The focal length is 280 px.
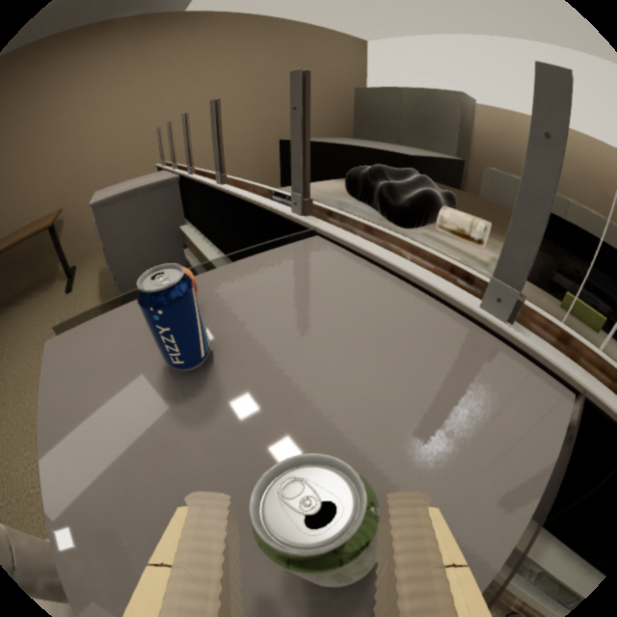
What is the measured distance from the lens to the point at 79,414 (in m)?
0.245

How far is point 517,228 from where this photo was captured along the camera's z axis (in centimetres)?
28.8

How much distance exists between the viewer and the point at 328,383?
307 millimetres

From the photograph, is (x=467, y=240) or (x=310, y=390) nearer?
(x=310, y=390)

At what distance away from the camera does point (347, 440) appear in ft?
0.818

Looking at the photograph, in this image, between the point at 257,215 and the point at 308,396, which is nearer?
the point at 308,396

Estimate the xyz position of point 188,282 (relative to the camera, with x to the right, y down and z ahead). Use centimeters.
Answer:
(-12.6, -2.7, 27.1)

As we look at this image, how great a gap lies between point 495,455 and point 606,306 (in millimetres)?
428

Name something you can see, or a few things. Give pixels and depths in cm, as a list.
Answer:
- blue soda can (172, 307): 25.3 cm
- green soda can (310, 516): 9.8 cm
- black lumpy blob (367, 185): 74.8 cm
- small pale cylinder (472, 232): 56.0 cm

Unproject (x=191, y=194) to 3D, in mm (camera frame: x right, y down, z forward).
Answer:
(-733, -715, 1523)

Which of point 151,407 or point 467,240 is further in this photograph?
point 467,240

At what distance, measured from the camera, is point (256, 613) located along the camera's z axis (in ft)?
0.378

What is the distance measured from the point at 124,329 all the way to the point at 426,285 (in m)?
0.506

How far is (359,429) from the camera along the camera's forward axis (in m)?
0.259

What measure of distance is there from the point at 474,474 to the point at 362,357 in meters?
0.195

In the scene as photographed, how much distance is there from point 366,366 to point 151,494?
277 millimetres

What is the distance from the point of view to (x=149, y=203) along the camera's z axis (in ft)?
4.975

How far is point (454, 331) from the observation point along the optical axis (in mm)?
373
